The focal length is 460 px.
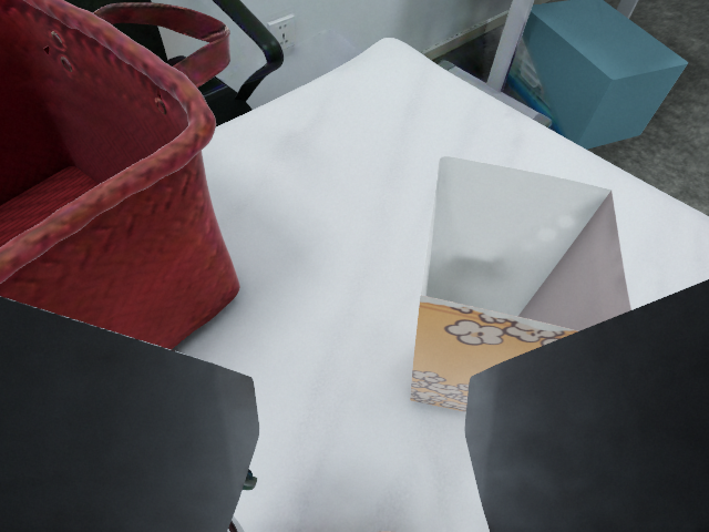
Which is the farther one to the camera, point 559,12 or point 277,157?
point 559,12

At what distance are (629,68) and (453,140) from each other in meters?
1.29

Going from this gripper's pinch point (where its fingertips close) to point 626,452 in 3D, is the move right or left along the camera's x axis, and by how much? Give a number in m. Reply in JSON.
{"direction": "right", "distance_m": 0.016}

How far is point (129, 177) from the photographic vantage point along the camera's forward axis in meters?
0.23

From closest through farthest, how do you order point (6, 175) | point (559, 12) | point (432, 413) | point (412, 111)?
point (432, 413) < point (6, 175) < point (412, 111) < point (559, 12)

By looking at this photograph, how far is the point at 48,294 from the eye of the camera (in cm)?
23.5

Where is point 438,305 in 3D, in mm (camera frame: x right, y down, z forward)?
(36, 17, 198)

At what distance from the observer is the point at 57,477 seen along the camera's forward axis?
0.103 feet

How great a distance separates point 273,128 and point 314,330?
25.7 cm

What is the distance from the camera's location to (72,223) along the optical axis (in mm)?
219

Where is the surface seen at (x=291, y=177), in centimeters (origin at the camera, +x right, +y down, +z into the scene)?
(-6.3, -9.0, 47.3)

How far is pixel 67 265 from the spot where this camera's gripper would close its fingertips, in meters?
0.22

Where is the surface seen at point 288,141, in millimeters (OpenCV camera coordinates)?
(-71, -136, 505)

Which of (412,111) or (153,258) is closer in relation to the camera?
(153,258)

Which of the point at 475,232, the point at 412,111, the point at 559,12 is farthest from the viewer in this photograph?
the point at 559,12

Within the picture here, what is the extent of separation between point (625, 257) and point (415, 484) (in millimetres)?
293

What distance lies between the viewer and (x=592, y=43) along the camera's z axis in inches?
59.20

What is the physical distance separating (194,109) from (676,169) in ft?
6.03

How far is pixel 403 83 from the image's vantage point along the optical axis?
57.7 cm

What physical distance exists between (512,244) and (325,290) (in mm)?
172

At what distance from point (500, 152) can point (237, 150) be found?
287 mm

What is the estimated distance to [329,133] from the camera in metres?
0.52

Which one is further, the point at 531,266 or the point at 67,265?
the point at 531,266

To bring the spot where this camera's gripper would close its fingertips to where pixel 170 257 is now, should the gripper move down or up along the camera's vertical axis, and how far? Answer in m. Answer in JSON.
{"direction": "up", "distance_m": 0.028}

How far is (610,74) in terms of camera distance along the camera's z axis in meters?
1.40

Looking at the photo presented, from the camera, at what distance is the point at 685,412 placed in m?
0.02

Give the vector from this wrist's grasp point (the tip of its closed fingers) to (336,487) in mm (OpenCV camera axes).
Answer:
(-13, 125, 232)
